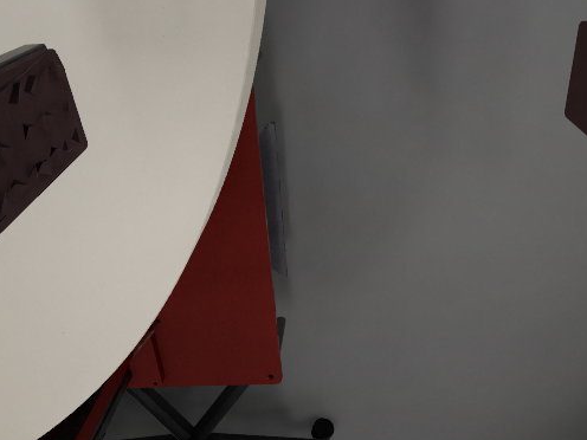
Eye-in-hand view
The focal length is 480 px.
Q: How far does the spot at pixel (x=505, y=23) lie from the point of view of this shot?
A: Approximately 76.0 centimeters.
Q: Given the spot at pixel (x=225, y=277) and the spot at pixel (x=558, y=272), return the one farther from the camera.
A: That would be the spot at pixel (x=558, y=272).
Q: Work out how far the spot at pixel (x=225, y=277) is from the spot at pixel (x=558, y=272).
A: Approximately 74.2 centimeters.
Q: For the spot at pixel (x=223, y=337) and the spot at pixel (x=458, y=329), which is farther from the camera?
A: The spot at pixel (x=458, y=329) is deeper.
